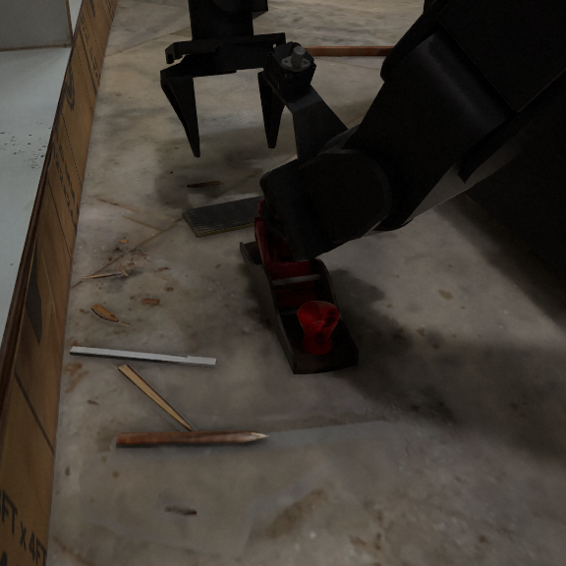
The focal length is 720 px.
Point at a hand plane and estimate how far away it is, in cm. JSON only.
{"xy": [302, 333], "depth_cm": 54.1}
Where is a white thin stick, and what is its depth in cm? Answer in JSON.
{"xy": [132, 355], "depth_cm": 52.7}
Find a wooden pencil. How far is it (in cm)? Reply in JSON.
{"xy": [139, 439], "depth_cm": 45.1}
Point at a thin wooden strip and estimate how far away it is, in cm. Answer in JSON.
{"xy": [136, 379], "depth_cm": 50.4}
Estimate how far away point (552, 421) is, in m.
0.464
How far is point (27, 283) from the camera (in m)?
0.422
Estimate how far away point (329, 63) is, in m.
1.133
